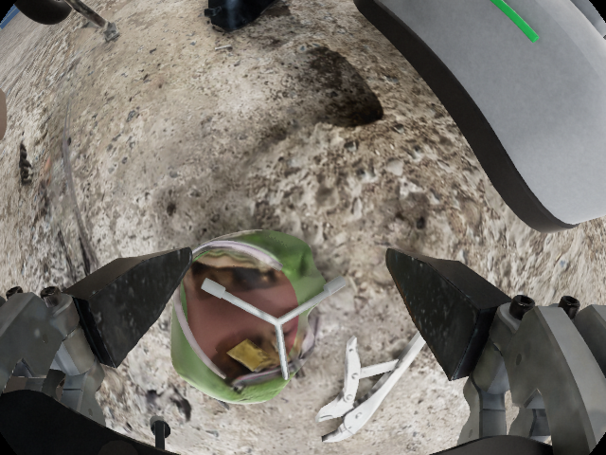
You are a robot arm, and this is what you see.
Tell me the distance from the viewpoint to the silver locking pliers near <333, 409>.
It's roughly 23.1 centimeters from the lens.
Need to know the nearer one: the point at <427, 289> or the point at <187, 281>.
The point at <427, 289> is the nearer one.
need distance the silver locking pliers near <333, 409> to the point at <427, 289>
Roughly 25.3 centimeters.
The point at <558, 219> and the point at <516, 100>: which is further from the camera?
The point at <558, 219> sits farther back.
